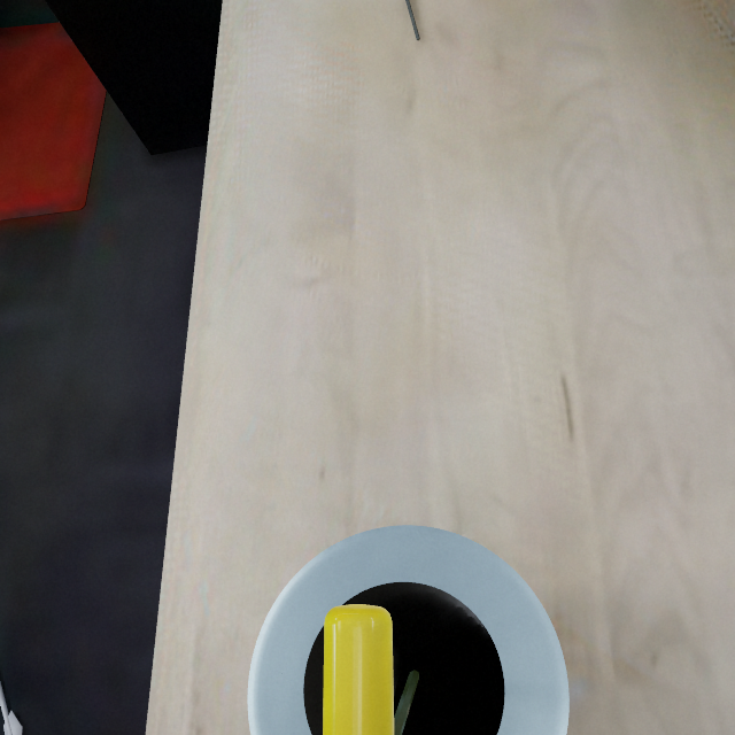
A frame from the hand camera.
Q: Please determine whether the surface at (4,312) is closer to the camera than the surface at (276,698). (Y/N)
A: N
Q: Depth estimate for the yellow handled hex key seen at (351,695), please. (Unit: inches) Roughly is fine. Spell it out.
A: five inches
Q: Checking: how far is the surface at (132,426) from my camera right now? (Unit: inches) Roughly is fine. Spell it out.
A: sixty inches
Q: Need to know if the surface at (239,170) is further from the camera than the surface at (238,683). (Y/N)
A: Y
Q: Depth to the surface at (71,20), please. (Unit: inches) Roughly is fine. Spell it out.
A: fifty-eight inches
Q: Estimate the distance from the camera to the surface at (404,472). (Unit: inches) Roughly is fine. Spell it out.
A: seventeen inches
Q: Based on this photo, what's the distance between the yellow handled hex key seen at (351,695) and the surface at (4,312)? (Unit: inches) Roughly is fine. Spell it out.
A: sixty-nine inches
